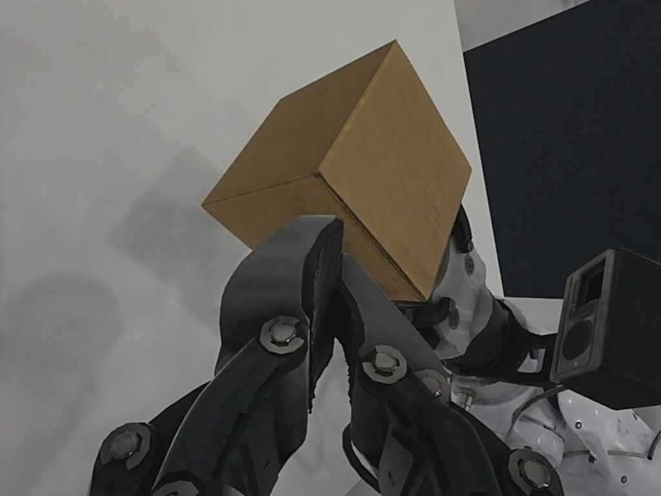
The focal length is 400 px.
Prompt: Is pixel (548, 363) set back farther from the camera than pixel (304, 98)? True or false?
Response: True.

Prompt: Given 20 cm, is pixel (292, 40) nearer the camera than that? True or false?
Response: False.

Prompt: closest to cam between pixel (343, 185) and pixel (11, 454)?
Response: pixel (343, 185)

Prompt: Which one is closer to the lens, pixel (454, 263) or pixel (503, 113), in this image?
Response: pixel (454, 263)

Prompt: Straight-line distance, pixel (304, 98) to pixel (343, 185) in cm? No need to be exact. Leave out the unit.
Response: 8

